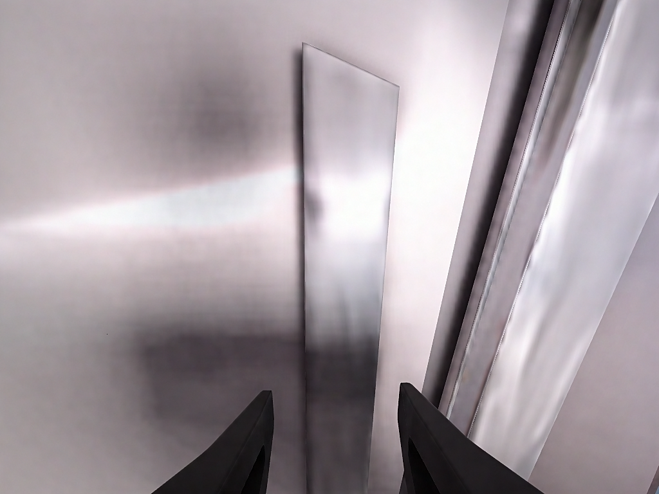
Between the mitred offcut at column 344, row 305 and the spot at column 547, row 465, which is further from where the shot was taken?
spot at column 547, row 465

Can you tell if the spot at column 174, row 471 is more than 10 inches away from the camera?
No.

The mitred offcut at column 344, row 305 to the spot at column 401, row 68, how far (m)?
0.067

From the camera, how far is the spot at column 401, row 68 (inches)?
3.7

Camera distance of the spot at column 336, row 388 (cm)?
11.7

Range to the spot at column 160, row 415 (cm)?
13.6

